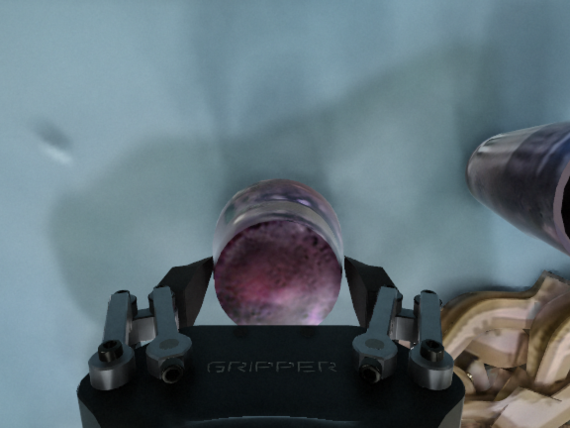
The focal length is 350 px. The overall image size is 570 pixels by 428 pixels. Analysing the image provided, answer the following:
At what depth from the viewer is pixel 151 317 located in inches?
5.07

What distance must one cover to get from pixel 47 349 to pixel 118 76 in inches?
8.21

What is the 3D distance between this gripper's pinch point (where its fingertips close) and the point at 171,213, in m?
0.09

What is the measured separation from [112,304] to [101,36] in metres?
0.19

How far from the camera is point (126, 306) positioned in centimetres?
10.9

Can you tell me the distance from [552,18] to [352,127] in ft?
0.45

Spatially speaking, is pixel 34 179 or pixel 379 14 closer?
pixel 379 14

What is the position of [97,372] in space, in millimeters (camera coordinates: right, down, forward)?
(-43, 36, 80)

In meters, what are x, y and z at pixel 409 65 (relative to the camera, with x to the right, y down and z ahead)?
(0.078, -0.093, 0.224)

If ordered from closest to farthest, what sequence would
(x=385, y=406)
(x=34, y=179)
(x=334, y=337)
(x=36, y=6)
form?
1. (x=385, y=406)
2. (x=334, y=337)
3. (x=36, y=6)
4. (x=34, y=179)

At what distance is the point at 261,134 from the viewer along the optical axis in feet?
0.76

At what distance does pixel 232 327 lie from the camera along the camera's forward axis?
10.9cm

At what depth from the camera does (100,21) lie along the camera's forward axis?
0.711ft

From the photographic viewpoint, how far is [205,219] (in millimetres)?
246

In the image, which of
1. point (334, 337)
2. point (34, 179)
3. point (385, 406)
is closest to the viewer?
point (385, 406)

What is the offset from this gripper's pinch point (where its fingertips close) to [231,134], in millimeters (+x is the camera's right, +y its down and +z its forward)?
(-32, -77, 31)

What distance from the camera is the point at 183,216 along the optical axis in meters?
0.24

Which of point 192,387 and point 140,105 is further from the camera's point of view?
point 140,105

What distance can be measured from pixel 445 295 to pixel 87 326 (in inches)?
10.49

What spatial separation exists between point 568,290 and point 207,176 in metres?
0.27

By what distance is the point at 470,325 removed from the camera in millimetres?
251

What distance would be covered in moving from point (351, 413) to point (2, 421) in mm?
341

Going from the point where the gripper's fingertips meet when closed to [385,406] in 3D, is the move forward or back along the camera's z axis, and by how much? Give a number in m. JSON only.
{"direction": "back", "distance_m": 0.124}

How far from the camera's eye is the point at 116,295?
0.378 ft

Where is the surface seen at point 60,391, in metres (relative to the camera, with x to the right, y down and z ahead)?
(-0.176, 0.139, 0.277)

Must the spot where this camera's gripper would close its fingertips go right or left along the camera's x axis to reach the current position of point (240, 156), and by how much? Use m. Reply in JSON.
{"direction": "left", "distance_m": 0.025}
